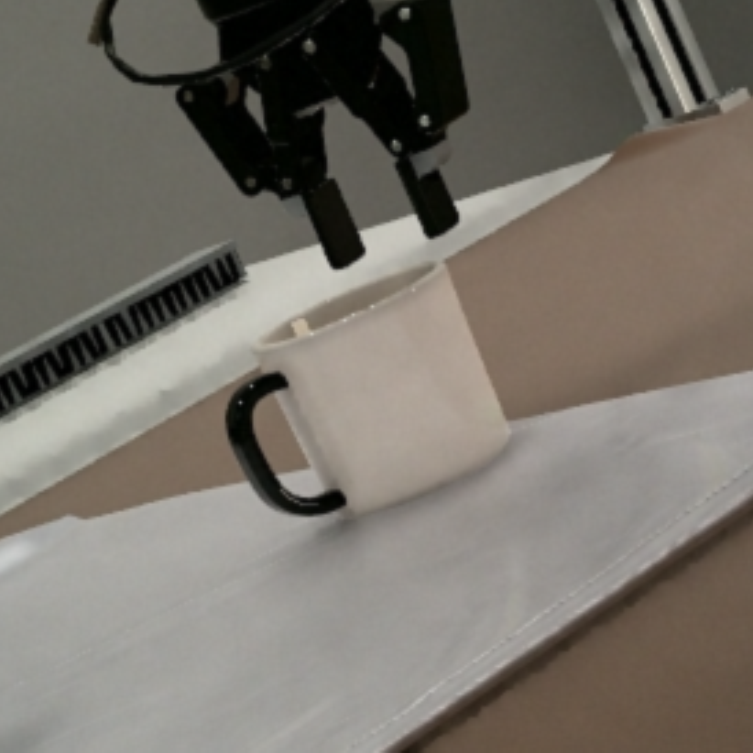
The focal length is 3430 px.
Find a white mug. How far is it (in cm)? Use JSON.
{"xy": [377, 388], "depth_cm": 151.0}
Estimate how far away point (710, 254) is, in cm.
186.3
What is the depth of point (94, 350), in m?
2.666
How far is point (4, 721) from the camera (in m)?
1.443
